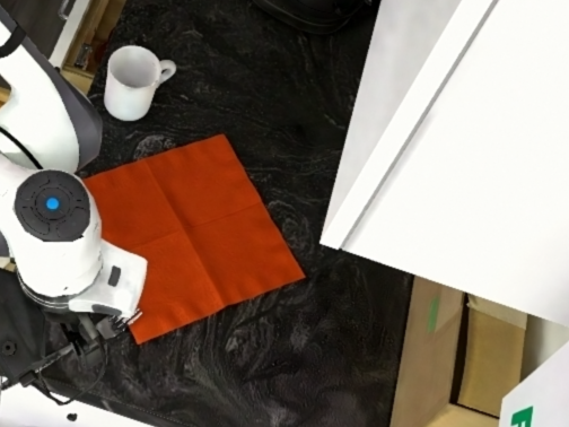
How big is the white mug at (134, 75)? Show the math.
Actual size: about 10.3 cm
Endpoints: (109, 111), (151, 52)
Size in the image = sqrt((151 - 109)^2 + (111 - 52)^2) = 72 px
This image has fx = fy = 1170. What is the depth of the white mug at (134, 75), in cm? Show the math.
Distance from the camera = focal length * actual size / size in the image = 1170 * 10.3 / 72 = 167.4 cm
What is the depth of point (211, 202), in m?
1.588
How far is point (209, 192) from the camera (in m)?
1.596
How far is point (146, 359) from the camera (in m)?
1.456
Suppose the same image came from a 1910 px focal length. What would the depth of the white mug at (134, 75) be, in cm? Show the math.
Distance from the camera = focal length * actual size / size in the image = 1910 * 10.3 / 72 = 273.2 cm
